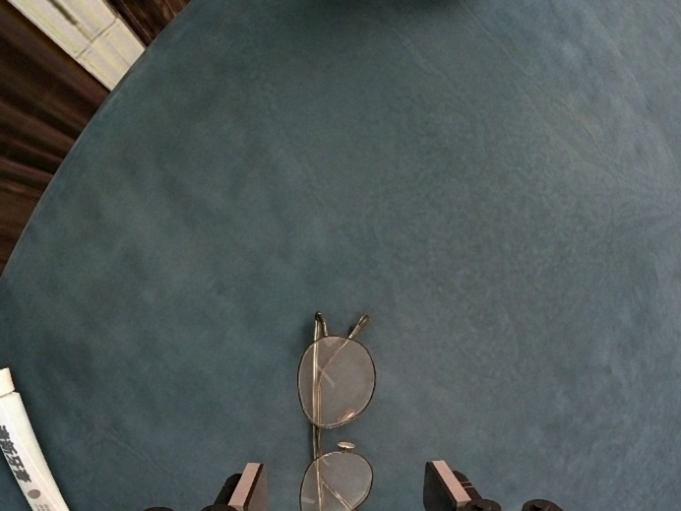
Q: How far ahead of your fingertips is the glasses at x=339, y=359, counting only the way the gripper faces?
A: 2.8 inches
Q: find the forward offset of the spot at x=460, y=51 from the fingertips along the gripper's pointing direction
A: 3.5 inches
Q: How far must the arm move sideways so the gripper is aligned with the spot at x=460, y=51?
A: right 3.4 inches
